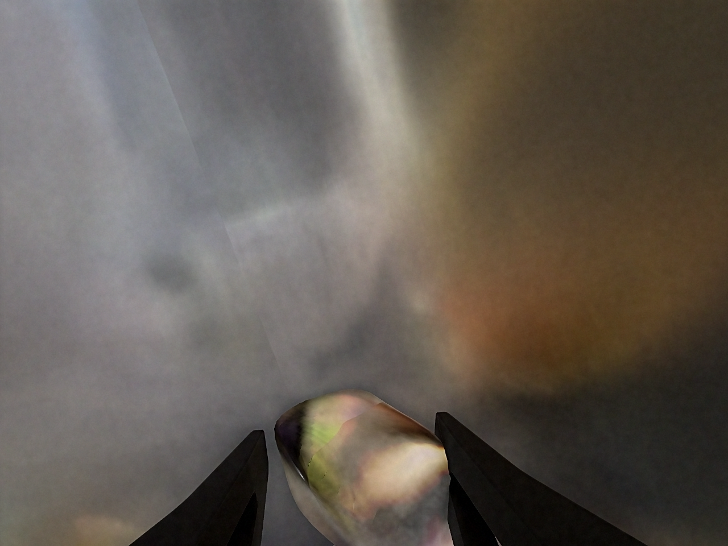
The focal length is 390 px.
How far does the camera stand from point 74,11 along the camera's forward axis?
7.8 cm

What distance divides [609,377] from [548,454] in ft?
0.10

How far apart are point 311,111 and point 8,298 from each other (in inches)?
3.02

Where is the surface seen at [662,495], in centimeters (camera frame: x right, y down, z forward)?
(4.9, 3.7, 6.4)

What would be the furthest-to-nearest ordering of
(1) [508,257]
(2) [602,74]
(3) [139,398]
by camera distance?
(3) [139,398]
(1) [508,257]
(2) [602,74]

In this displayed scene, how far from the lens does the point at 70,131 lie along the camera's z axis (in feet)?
0.27

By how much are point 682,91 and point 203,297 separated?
9.7cm

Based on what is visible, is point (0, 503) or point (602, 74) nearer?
point (602, 74)

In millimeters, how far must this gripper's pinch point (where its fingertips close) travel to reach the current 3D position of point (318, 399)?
15

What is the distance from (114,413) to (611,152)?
0.369ft

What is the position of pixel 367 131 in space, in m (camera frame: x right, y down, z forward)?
(0.001, -0.033, 0.089)

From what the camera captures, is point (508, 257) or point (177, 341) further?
point (177, 341)

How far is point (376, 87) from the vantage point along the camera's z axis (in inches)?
3.27

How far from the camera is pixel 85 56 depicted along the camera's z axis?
8.0 cm

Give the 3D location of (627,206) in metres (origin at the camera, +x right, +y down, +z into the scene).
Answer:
(0.035, -0.009, 0.051)

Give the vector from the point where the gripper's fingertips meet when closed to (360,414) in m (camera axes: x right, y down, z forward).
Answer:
(0.003, -0.007, 0.000)

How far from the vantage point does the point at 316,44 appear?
8.7 cm

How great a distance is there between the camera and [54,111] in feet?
0.26

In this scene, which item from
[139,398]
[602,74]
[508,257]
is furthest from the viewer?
[139,398]

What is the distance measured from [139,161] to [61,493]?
0.260 ft

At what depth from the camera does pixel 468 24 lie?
0.198ft

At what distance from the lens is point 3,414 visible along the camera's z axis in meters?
0.08

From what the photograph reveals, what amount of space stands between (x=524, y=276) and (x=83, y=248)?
9.2 centimetres

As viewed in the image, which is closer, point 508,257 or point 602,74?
point 602,74

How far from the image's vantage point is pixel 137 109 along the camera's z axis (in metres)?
0.09

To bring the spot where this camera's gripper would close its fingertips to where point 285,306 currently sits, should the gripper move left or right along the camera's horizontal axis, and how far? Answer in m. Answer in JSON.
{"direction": "left", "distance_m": 0.018}
